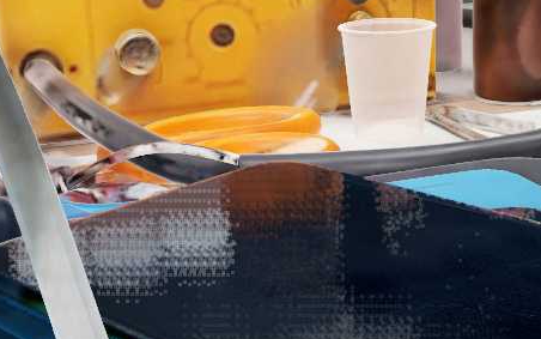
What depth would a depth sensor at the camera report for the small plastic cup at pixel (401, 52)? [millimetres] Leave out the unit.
367
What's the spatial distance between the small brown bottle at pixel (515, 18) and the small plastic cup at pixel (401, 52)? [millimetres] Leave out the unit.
78
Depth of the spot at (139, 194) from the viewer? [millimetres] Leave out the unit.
313
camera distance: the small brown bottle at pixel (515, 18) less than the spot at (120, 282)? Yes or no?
no
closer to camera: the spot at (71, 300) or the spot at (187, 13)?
spot at (71, 300)
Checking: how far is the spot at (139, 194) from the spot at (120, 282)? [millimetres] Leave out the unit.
160
